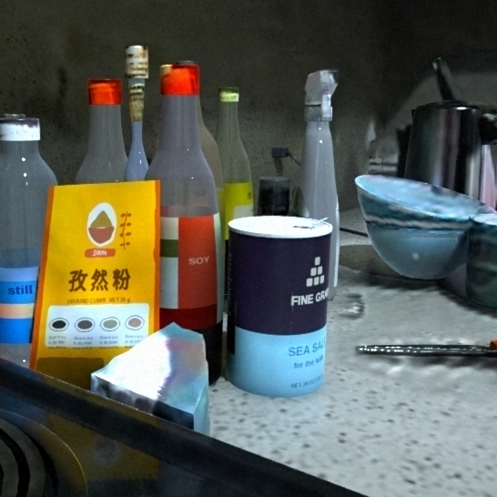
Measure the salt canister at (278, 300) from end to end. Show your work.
Real span ≈ 15.5 cm
Endpoints: (277, 397), (280, 215)
Span in pixels = √((280 - 277)² + (397 - 215)²) = 182 px
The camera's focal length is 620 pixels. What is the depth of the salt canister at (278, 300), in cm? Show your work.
Depth = focal length · real span / span in pixels = 620 · 15.5 / 182 = 52.8 cm
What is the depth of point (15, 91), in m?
0.707
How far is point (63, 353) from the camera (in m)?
0.482
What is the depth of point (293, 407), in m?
0.497
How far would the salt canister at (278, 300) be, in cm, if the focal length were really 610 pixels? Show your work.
Depth = focal length · real span / span in pixels = 610 · 15.5 / 182 = 52.0 cm
